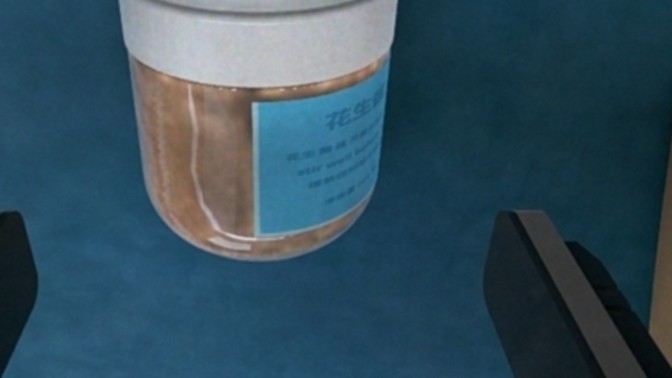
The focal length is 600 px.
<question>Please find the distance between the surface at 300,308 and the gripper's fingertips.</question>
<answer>16.5 cm.</answer>
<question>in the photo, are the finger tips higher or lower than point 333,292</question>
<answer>Higher.</answer>
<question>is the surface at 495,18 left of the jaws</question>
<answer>No.</answer>
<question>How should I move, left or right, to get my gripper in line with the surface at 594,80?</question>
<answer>Right.</answer>
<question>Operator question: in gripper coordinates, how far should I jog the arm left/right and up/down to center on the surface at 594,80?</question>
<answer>Right by 11.5 cm / down by 1.8 cm.</answer>
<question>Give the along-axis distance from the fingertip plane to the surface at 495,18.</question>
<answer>10.0 cm.</answer>
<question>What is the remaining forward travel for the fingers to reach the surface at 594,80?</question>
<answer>10.0 cm.</answer>
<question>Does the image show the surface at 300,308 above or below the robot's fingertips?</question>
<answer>Below.</answer>
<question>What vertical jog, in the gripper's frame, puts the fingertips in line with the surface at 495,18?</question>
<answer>Up by 0.5 cm.</answer>
